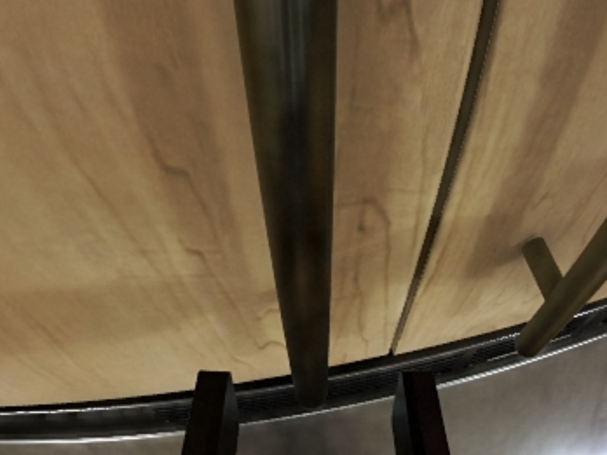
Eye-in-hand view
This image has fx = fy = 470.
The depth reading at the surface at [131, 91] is 8.6 centimeters.
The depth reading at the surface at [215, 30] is 7.9 centimeters.
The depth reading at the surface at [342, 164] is 11.4 centimeters.
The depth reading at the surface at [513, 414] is 27.6 centimeters.
